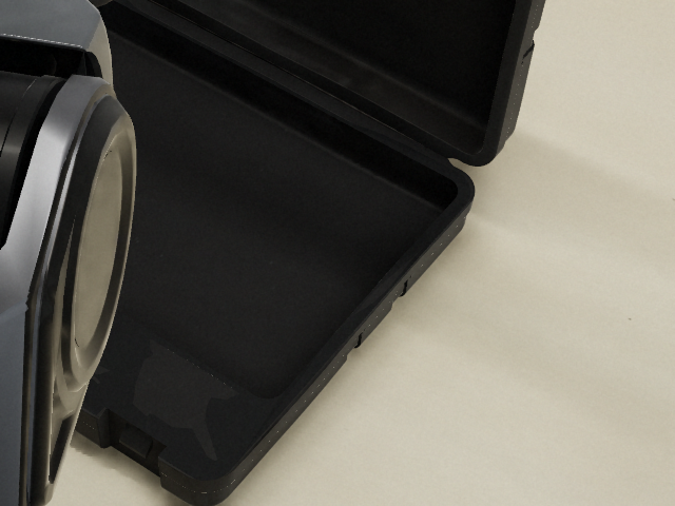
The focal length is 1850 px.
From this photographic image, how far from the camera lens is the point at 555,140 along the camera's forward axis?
0.938 metres

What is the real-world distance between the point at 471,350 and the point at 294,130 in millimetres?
154

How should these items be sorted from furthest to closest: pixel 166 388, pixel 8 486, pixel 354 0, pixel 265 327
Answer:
pixel 354 0 > pixel 265 327 > pixel 166 388 > pixel 8 486

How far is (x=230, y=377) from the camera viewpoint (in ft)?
2.691

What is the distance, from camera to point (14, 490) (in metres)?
0.322

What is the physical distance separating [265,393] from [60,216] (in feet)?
1.663

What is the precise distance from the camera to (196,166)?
902 mm

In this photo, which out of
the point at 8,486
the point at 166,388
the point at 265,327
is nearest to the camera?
the point at 8,486

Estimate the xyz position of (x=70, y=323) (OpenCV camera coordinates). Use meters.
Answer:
(-0.046, 0.012, 0.321)

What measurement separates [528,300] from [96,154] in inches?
22.15

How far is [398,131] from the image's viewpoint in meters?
0.892

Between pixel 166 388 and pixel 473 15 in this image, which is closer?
pixel 166 388

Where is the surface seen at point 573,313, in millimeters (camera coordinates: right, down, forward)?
(110, 28, 865)

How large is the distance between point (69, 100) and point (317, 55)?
1.947 feet

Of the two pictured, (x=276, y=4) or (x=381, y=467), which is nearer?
(x=381, y=467)

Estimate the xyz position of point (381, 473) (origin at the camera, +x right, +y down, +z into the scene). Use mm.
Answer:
(19, 96, 800)

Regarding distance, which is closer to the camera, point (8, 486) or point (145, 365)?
point (8, 486)

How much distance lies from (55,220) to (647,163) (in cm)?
65.1

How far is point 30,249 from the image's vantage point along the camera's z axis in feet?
1.011

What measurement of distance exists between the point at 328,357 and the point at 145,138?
175 millimetres

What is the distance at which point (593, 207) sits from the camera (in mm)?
910

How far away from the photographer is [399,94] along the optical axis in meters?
0.899

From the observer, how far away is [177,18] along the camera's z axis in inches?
36.82
